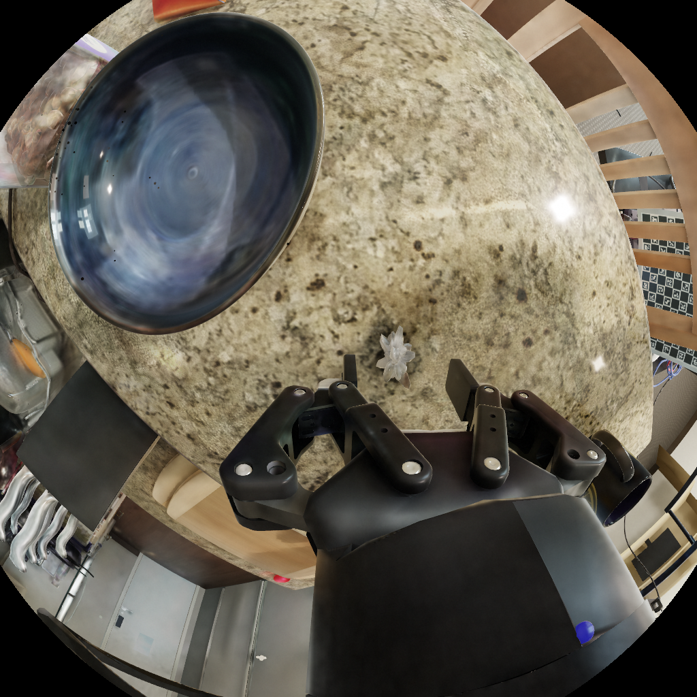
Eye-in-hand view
camera distance difference the bowl seen at column 177, row 158 vs the surface at column 305, row 67: 2.2 in
sensor-to-surface at column 425, row 56 distance: 4.7 in
depth at the surface at column 199, row 380: 8.4 in
3D dist the surface at column 199, row 380 to the surface at column 425, row 56: 12.2 in
the surface at column 324, row 507 depth (from camera): 2.6 in
depth offset the surface at column 348, row 150 relative to the surface at column 593, row 448: 3.0 in
the surface at column 363, row 183 range from camera: 6.3 in
